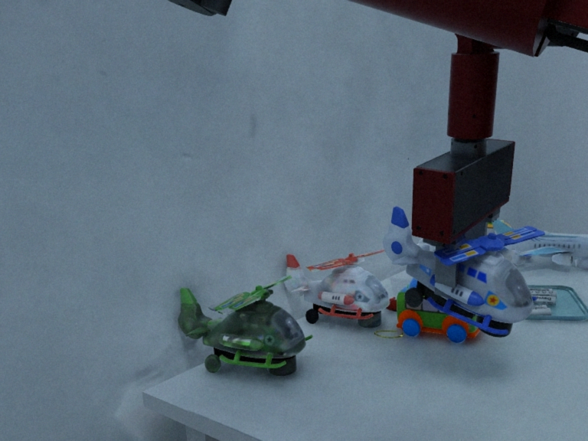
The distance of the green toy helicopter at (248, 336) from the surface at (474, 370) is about 286 millimeters.
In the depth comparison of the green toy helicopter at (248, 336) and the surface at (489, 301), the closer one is the surface at (489, 301).
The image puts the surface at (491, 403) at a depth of 587 millimeters.
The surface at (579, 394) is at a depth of 591 millimeters.
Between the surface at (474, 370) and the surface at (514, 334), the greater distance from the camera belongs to the surface at (514, 334).
